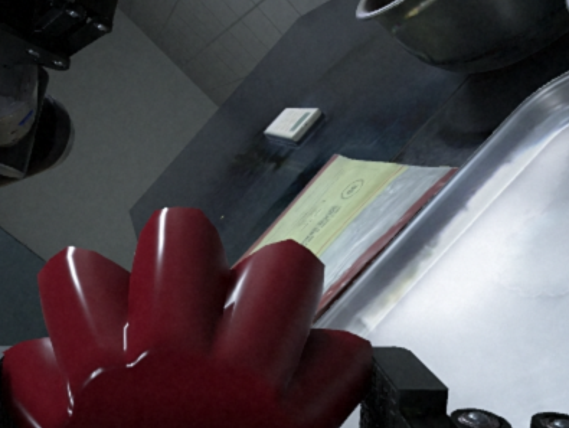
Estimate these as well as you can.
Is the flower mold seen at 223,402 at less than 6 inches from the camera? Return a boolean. true
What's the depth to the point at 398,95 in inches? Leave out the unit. 24.8
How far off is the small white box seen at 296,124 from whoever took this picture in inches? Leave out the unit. 31.4
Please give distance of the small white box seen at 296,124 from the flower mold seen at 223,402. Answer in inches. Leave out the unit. 29.4
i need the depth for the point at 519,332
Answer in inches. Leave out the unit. 10.8
